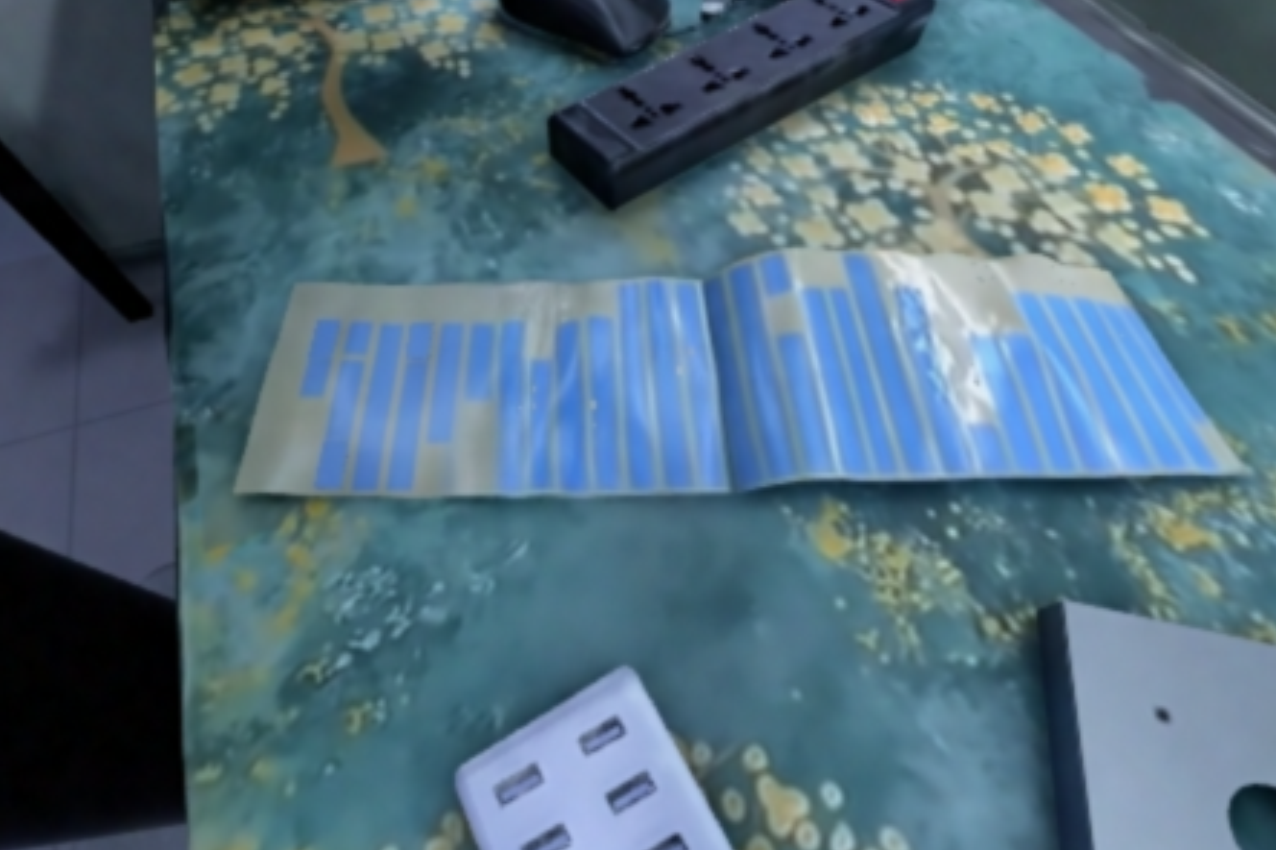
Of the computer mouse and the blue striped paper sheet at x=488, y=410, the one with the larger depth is the computer mouse.
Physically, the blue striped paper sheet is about 364 mm in length.
